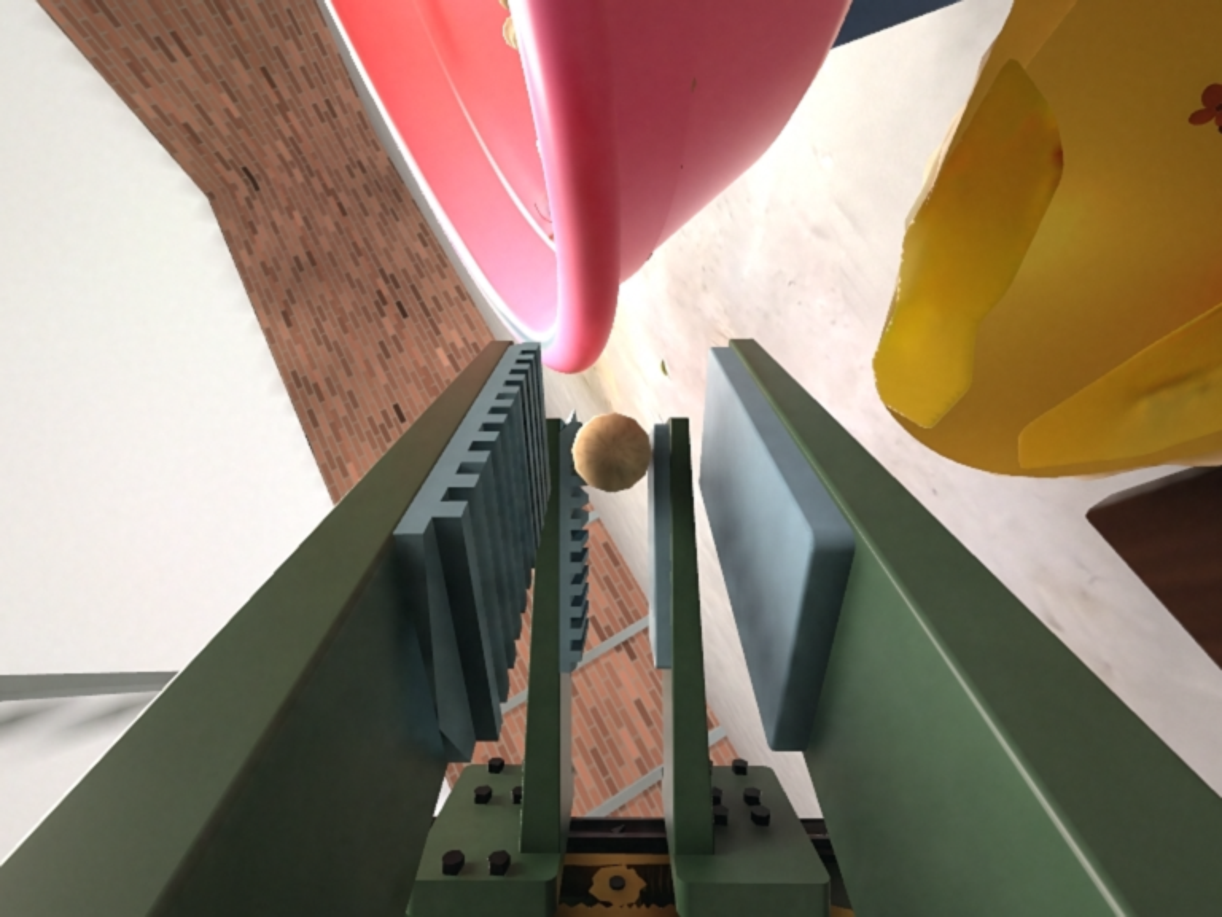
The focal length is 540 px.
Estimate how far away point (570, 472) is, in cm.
10.2
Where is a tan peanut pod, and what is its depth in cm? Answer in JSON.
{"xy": [616, 441], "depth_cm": 8.5}
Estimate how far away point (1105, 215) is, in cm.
32.1
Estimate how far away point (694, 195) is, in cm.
20.7
